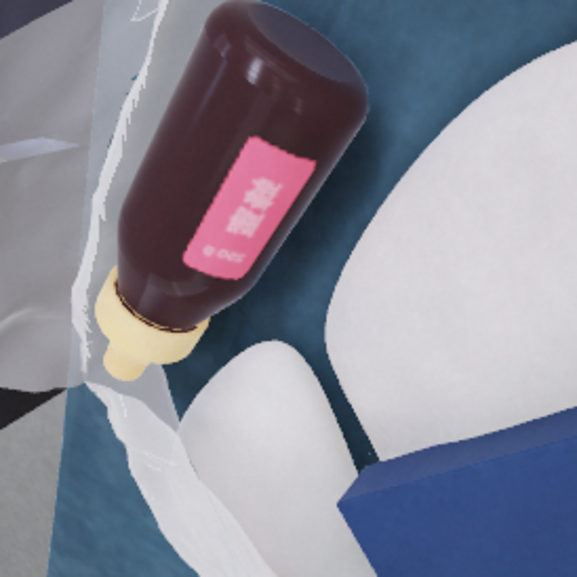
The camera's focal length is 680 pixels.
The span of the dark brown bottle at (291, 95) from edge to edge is fifty-three millimetres.
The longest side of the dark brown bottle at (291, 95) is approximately one hundred fourteen millimetres.
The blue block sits one hundred eighty-eight millimetres from the camera.
